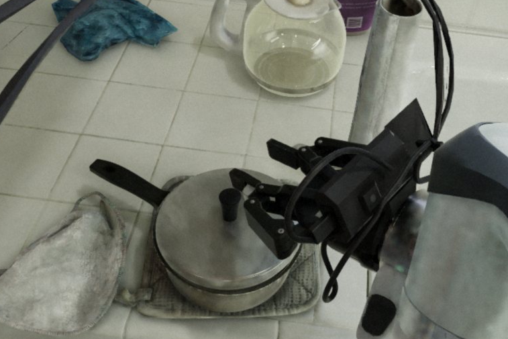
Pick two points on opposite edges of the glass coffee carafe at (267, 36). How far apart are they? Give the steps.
Real span ≈ 21.2 cm
Edge pixels: (210, 36), (346, 36)
Span in pixels = 346 − 210 = 136 px
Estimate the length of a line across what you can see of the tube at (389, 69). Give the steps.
Real span ≈ 4.9 cm
Edge pixels: (363, 64), (407, 74)
Span in pixels = √((407 − 363)² + (74 − 64)²) = 45 px
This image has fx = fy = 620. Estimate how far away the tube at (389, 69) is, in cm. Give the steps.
Depth = focal length × real span / span in pixels = 620 × 4.9 / 45 = 67.5 cm
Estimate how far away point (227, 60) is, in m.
0.98
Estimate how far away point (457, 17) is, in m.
1.09
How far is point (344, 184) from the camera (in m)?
0.43
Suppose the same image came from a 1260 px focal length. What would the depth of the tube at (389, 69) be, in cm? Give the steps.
Depth = focal length × real span / span in pixels = 1260 × 4.9 / 45 = 137.2 cm
